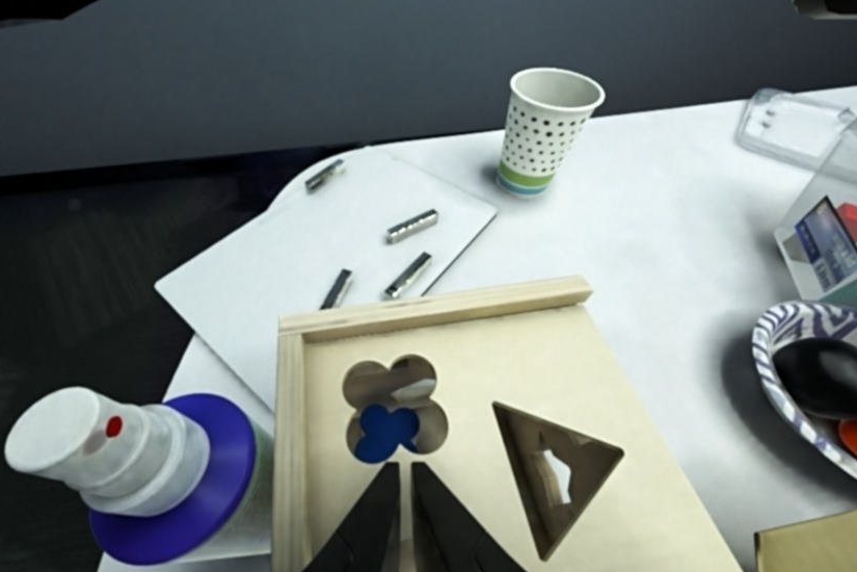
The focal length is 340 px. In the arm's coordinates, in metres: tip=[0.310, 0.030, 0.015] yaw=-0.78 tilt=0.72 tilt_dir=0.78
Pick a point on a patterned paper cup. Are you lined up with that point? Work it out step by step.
Patterned paper cup: pixel (540, 152)
Where the gripper would land if it went straight down: (402, 488)
Gap right in the picture ≈ 0.149 m
Gap up in the picture ≈ 0.302 m
Picture right, in the arm's axes = (cos(yaw), sin(yaw)) = (cos(-0.78), sin(-0.78)) = (0.711, -0.703)
Picture up, in the arm's axes = (-sin(yaw), cos(yaw)) = (0.703, 0.711)
Move = gap right × picture right + gap up × picture up = 0.149 × (0.711, -0.703) + 0.302 × (0.703, 0.711) = (0.318, 0.110) m
Target = tip + move = (0.310, 0.030) + (0.318, 0.110) = (0.628, 0.140) m
Length of the move = √(0.318² + 0.110²) = 0.336 m
Lined up (within 0.02 m)? 0.336 ≥ 0.02, so no
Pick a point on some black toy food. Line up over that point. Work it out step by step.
Black toy food: pixel (849, 381)
Where the gripper would land if it went straight down: (402, 488)
Gap right in the picture ≈ 0.295 m
Gap up in the picture ≈ 0.068 m
Picture right, in the arm's axes = (cos(yaw), sin(yaw)) = (cos(-0.78), sin(-0.78)) = (0.711, -0.703)
Picture up, in the arm's axes = (-sin(yaw), cos(yaw)) = (0.703, 0.711)
Move = gap right × picture right + gap up × picture up = 0.295 × (0.711, -0.703) + 0.068 × (0.703, 0.711) = (0.258, -0.159) m
Target = tip + move = (0.310, 0.030) + (0.258, -0.159) = (0.568, -0.129) m
Length of the move = √(0.258² + (-0.159)²) = 0.303 m
Lined up before moving (within 0.02 m)? 0.303 ≥ 0.02, so no
